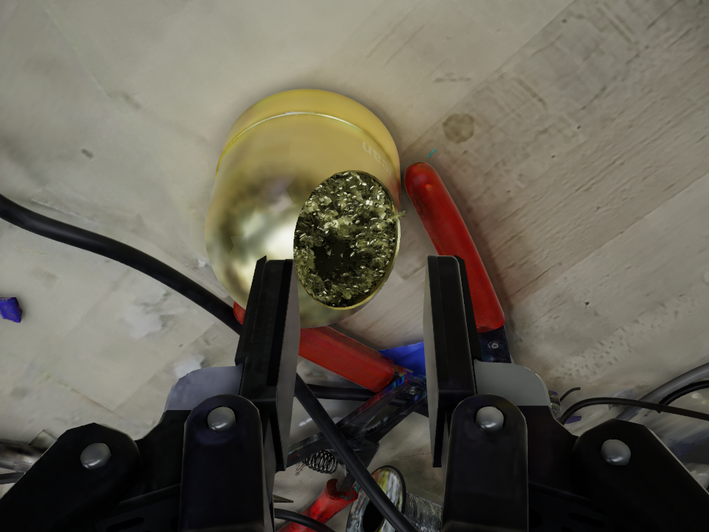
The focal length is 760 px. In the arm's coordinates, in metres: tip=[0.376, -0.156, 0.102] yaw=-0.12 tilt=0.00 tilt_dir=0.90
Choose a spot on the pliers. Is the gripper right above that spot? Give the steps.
Pliers: at (359, 441)
Spot straight below the gripper: (365, 40)
Gap right in the image ~ -0.005 m
Gap up in the image ~ -0.195 m
Image right, in the arm's axes = (cos(yaw), sin(yaw)) = (cos(-0.12), sin(-0.12)) = (0.993, -0.120)
Image up, in the arm's axes = (-sin(yaw), cos(yaw)) = (0.120, 0.993)
Move = gap right * image right + gap up * image up = -0.005 * (0.993, -0.120) + (-0.195) * (0.120, 0.993) = (-0.028, -0.193) m
Target = tip + move = (0.376, -0.156) + (-0.028, -0.193) = (0.348, -0.349) m
Distance to move = sqrt((-0.028)**2 + (-0.193)**2) = 0.195 m
Lined up (within 0.02 m)? 0.195 >= 0.02, so no
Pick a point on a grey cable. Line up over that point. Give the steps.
Grey cable: at (671, 384)
Spot straight below the gripper: (365, 40)
Gap right in the image ~ 0.147 m
Gap up in the image ~ -0.175 m
Image right, in the arm's axes = (cos(yaw), sin(yaw)) = (cos(-0.12), sin(-0.12)) = (0.993, -0.120)
Image up, in the arm's axes = (-sin(yaw), cos(yaw)) = (0.120, 0.993)
Move = gap right * image right + gap up * image up = 0.147 * (0.993, -0.120) + (-0.175) * (0.120, 0.993) = (0.125, -0.191) m
Target = tip + move = (0.376, -0.156) + (0.125, -0.191) = (0.501, -0.347) m
Distance to move = sqrt(0.125**2 + (-0.191)**2) = 0.228 m
Lined up already (within 0.02 m)? 0.228 >= 0.02, so no
